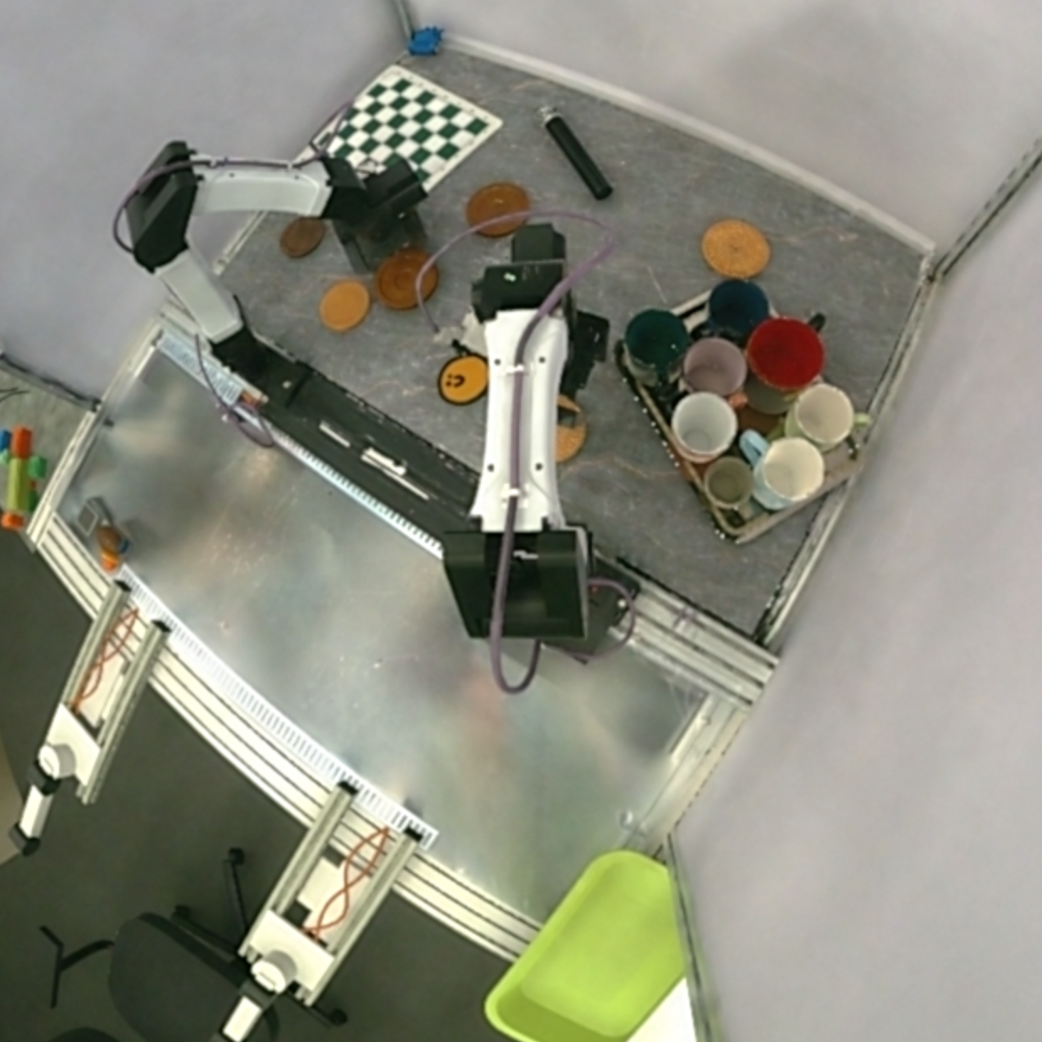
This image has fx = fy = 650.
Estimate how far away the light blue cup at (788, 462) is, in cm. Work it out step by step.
Actual size ≈ 8.8 cm
Edge pixels: (753, 472), (819, 455)
Size in the image = sqrt((819 - 753)^2 + (472 - 455)^2) = 68 px
Depth = focal length * actual size / size in the image = 650 * 8.8 / 68 = 84.1 cm
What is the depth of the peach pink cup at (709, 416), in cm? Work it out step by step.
Actual size ≈ 8.8 cm
Edge pixels: (709, 393), (709, 460)
Size in the image = 460 - 393 = 67 px
Depth = focal length * actual size / size in the image = 650 * 8.8 / 67 = 85.4 cm
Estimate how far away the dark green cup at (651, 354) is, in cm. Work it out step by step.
Actual size ≈ 10.8 cm
Edge pixels: (643, 382), (665, 309)
Size in the image = sqrt((665 - 643)^2 + (382 - 309)^2) = 76 px
Depth = focal length * actual size / size in the image = 650 * 10.8 / 76 = 92.4 cm
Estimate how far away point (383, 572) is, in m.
0.894
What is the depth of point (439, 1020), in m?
1.346
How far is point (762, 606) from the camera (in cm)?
86.0
